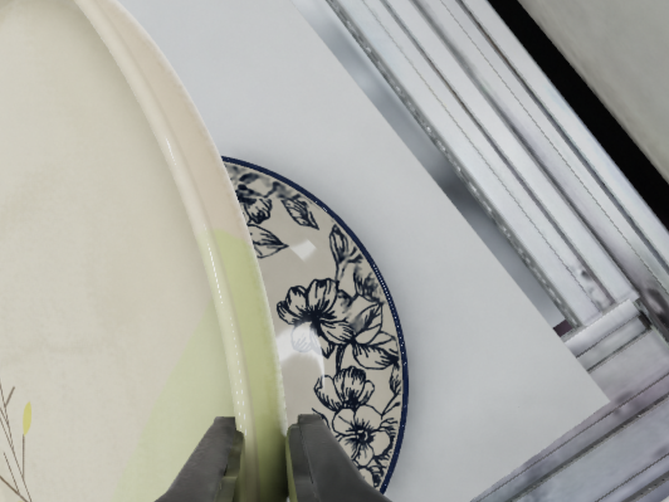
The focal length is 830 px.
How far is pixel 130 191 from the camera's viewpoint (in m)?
0.168

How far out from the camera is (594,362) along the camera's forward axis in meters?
0.409

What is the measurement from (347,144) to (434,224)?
5.8 centimetres

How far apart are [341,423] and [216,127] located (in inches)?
6.29

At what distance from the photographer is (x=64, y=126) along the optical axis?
0.188m

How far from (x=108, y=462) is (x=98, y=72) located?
0.089m

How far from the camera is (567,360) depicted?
38.6 cm

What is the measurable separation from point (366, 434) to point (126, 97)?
244mm

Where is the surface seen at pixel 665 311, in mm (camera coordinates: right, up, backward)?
(166, -31, -427)

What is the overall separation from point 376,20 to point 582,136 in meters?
0.122

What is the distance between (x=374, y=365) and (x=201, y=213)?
0.829 ft

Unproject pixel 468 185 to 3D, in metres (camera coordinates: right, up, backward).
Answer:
(0.069, 0.033, -0.439)

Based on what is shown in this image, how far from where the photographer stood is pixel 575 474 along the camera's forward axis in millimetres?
394

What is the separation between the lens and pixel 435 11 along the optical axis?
1.516 feet

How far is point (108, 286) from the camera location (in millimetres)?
179

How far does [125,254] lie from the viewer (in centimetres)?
17.1

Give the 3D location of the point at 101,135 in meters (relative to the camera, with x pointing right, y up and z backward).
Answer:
(-0.050, 0.024, -0.175)

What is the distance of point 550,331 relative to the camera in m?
0.389
